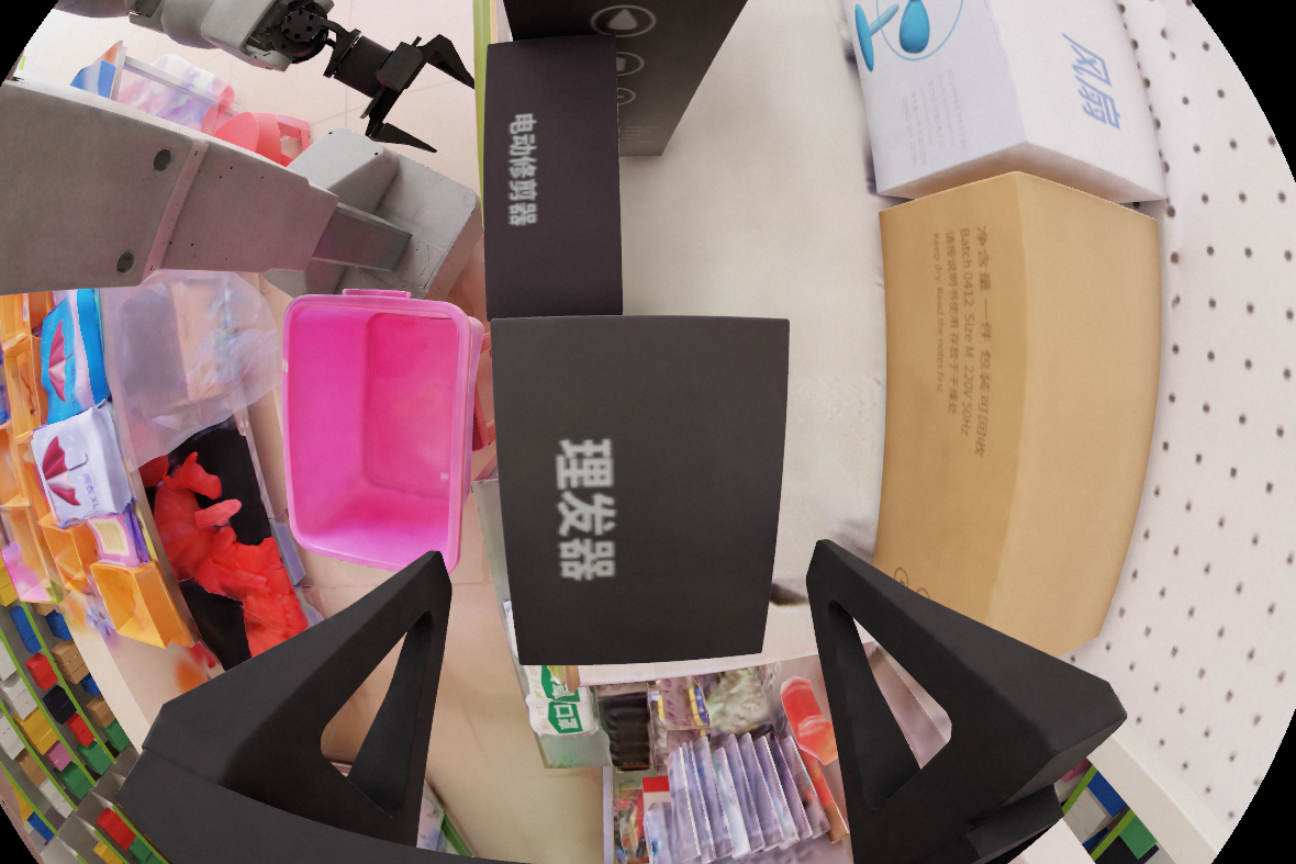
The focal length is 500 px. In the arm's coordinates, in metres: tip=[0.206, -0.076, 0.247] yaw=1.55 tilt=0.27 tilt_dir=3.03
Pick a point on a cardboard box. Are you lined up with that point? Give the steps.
Cardboard box: pixel (974, 288)
Where the gripper would land: (615, 421)
Error right in the picture ~ 0.164 m
Error up in the picture ~ 0.079 m
Picture right, in the arm's axes = (cos(yaw), sin(yaw)) = (cos(1.55), sin(1.55)) = (0.021, 1.000)
Picture up, in the arm's axes = (-sin(yaw), cos(yaw)) = (-1.000, 0.021)
Move = error right * picture right + error up * picture up = 0.164 * (0.021, 1.000) + 0.079 * (-1.000, 0.021) = (-0.076, 0.166) m
New position = tip + move = (0.206, -0.076) + (-0.076, 0.166) = (0.130, 0.090) m
Length of the move = sqrt((-0.076)**2 + 0.166**2) = 0.183 m
Lined up (within 0.02 m)? 0.183 >= 0.02, so no
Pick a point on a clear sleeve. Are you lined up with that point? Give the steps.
Clear sleeve: pixel (721, 822)
Where the gripper would land: (615, 421)
Error right in the picture ~ 0.083 m
Error up in the picture ~ -0.334 m
Picture right, in the arm's axes = (cos(yaw), sin(yaw)) = (cos(1.55), sin(1.55)) = (0.021, 1.000)
Picture up, in the arm's axes = (-sin(yaw), cos(yaw)) = (-1.000, 0.021)
Move = error right * picture right + error up * picture up = 0.083 * (0.021, 1.000) + (-0.334) * (-1.000, 0.021) = (0.336, 0.076) m
New position = tip + move = (0.206, -0.076) + (0.336, 0.076) = (0.542, 0.000) m
Length of the move = sqrt(0.336**2 + 0.076**2) = 0.344 m
Lined up (within 0.02 m)? 0.344 >= 0.02, so no
